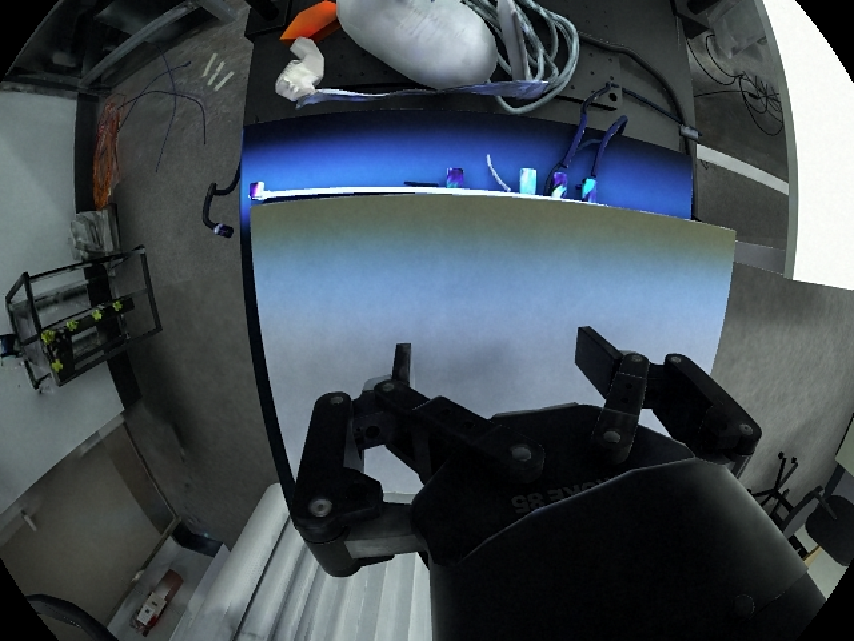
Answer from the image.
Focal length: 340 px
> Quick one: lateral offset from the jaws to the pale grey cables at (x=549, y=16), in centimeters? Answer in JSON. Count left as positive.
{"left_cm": -9.9}
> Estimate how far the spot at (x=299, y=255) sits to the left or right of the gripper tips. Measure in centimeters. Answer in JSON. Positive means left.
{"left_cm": 12.3}
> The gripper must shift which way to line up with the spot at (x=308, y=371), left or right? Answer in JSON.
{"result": "left"}
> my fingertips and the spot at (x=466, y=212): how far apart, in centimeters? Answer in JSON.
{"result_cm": 8.9}
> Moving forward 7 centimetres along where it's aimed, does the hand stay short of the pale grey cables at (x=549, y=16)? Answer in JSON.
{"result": true}
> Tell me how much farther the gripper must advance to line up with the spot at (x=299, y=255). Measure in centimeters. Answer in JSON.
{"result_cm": 6.8}
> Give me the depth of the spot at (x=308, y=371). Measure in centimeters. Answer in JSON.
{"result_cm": 24.9}
